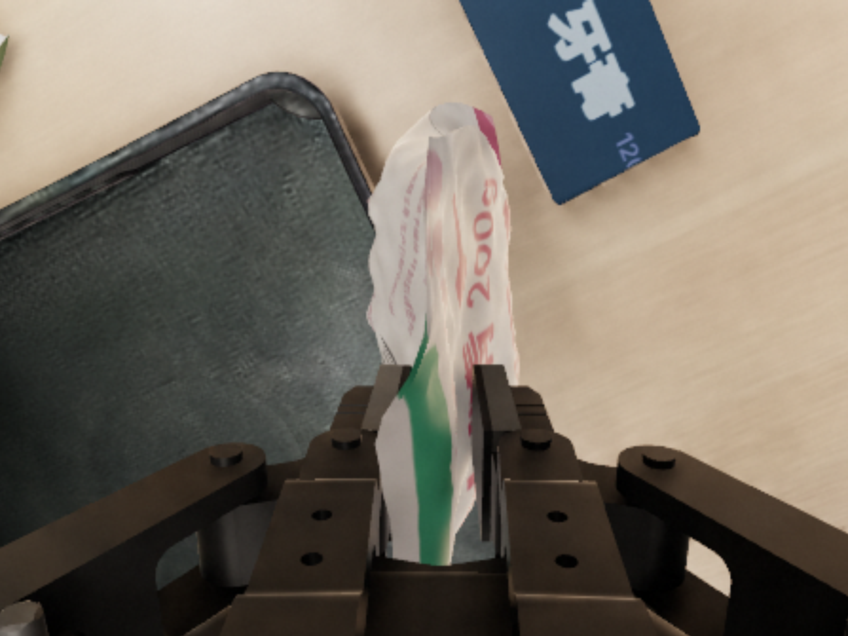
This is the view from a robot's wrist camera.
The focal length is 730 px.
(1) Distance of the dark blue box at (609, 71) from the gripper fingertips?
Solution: The gap is 154mm.
